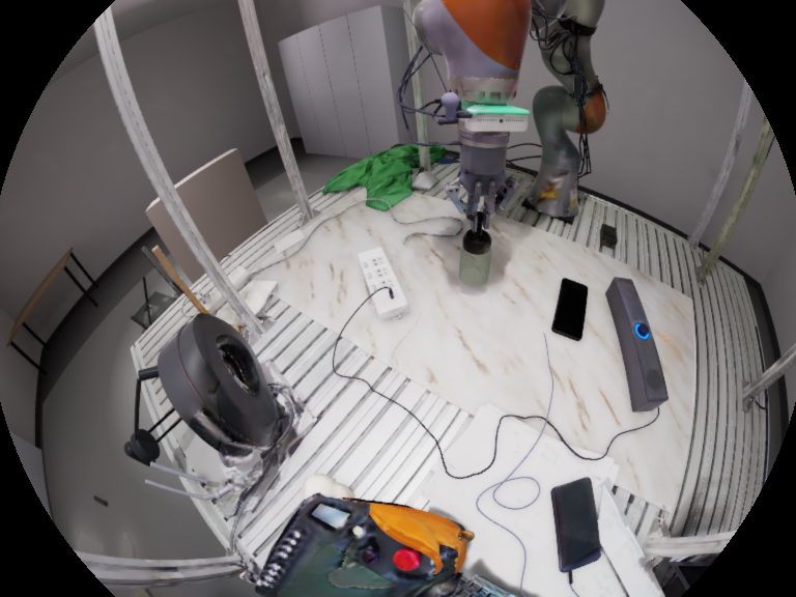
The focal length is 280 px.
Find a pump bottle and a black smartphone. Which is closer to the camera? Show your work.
Pump bottle: pixel (471, 269), depth ~ 55.7 cm
Black smartphone: pixel (580, 535), depth ~ 26.8 cm
Depths: 26.8 < 55.7
Answer: black smartphone
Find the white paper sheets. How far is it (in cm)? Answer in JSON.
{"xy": [504, 551], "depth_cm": 28.6}
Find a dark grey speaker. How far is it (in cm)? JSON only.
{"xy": [628, 301], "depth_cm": 48.6}
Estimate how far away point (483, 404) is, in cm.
46.2
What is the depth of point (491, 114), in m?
0.292
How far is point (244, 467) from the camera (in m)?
0.345
